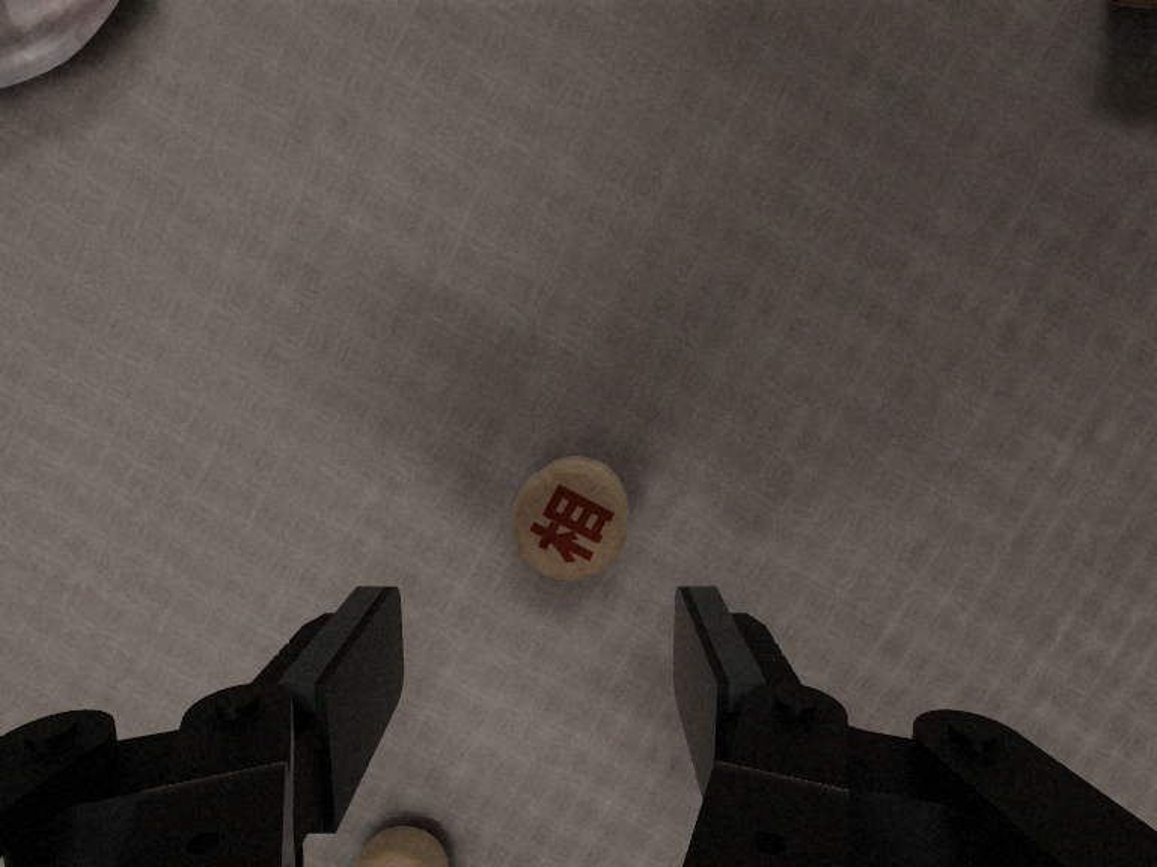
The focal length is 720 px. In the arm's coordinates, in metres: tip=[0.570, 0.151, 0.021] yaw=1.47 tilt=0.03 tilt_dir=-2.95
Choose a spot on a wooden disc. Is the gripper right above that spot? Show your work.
Wooden disc: at (555, 508)
Spot straight below the gripper: (550, 553)
Offset right in the picture ~ 0.002 m
Offset up in the picture ~ 0.020 m
Picture right, in the arm's axes = (cos(yaw), sin(yaw)) = (cos(1.47), sin(1.47)) = (0.101, 0.995)
Picture up, in the arm's axes = (-sin(yaw), cos(yaw)) = (-0.995, 0.101)
Move = offset right * picture right + offset up * picture up = 0.002 * (0.101, 0.995) + 0.020 * (-0.995, 0.101) = (-0.020, 0.004) m
New position = tip + move = (0.570, 0.151) + (-0.020, 0.004) = (0.550, 0.155) m
Length of the move = sqrt((-0.020)**2 + 0.004**2) = 0.02040 m
Lined up (within 0.02 m)? 0.02040 >= 0.02, so no
